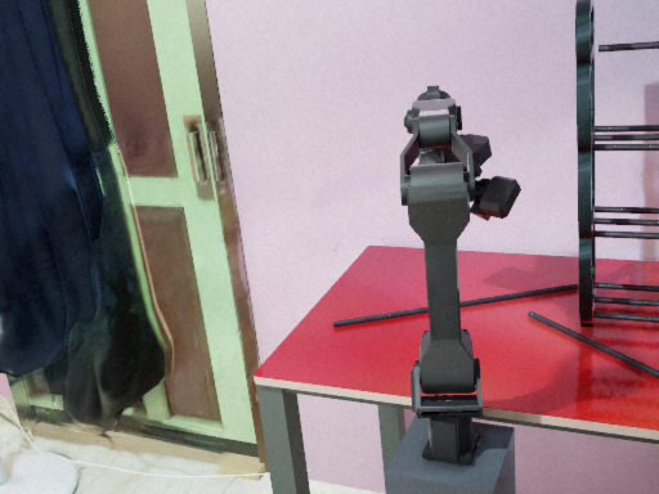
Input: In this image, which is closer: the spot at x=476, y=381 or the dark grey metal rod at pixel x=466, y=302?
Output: the spot at x=476, y=381
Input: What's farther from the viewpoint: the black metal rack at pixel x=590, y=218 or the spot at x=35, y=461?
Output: the spot at x=35, y=461
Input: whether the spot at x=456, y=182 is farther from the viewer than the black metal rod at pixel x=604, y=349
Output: no
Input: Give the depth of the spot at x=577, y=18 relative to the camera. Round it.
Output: about 1.10 meters
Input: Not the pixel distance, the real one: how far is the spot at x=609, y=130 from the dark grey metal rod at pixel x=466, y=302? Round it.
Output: about 0.39 meters
